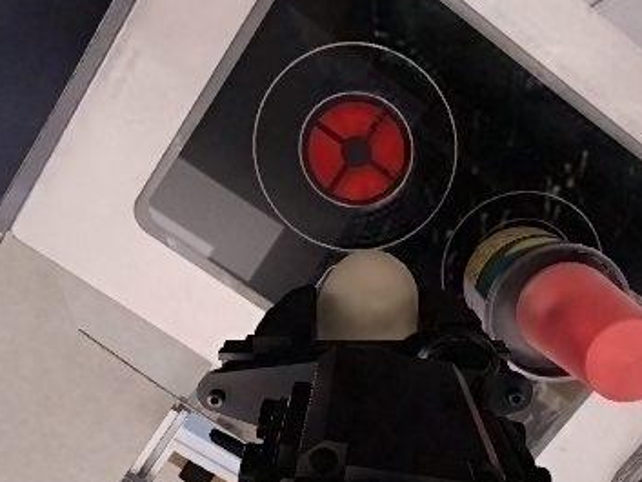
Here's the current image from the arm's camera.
* **depth reading for the red cup at 630,364 (millimetres):** 145
* **depth at pixel 455,428 (millimetres):** 67
* **3D distance between the red cup at 630,364 and pixel 639,213 (millimetres):** 130
* **front-most of pixel 486,477, pixel 639,213:** pixel 486,477
* **pixel 344,119-to-pixel 68,331 depth gap (millimetres):** 806
* **pixel 399,133 distance from viewpoint (millimetres):** 243
* **pixel 208,382 range from camera (millimetres):** 144
